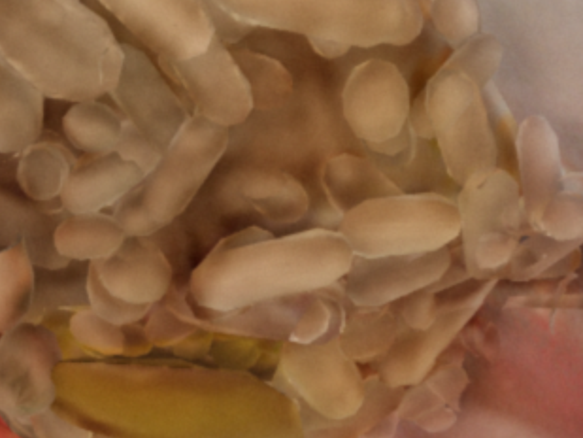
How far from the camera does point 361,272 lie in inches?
3.86

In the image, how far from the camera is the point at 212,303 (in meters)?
0.09

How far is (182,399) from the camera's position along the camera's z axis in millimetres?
109

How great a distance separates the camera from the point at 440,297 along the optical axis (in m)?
0.13

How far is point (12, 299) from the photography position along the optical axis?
0.10 meters

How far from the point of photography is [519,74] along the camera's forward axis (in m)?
0.10

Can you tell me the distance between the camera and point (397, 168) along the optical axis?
0.10 metres

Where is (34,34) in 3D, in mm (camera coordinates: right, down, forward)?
(-33, -24, 77)

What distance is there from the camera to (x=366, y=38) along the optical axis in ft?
0.27

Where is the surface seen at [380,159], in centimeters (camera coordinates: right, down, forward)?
(1.4, -0.9, 9.7)

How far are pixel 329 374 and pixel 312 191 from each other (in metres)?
0.04

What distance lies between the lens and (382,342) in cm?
12.6

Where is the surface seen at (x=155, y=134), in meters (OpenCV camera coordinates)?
(-0.019, -0.012, 0.088)
